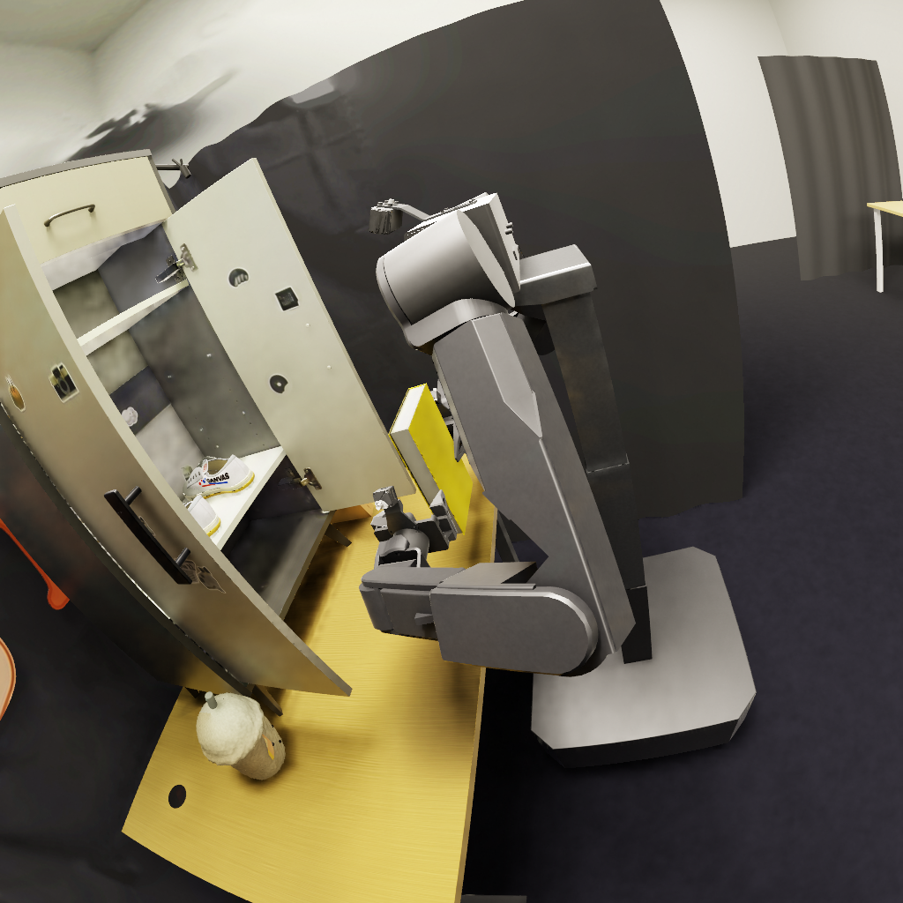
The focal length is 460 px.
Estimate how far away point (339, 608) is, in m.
0.974
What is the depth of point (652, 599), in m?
1.226
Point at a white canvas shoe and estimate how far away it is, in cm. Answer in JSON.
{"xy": [219, 473], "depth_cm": 87.1}
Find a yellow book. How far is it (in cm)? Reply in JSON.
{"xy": [416, 442], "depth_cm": 75.8}
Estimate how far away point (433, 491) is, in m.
0.824
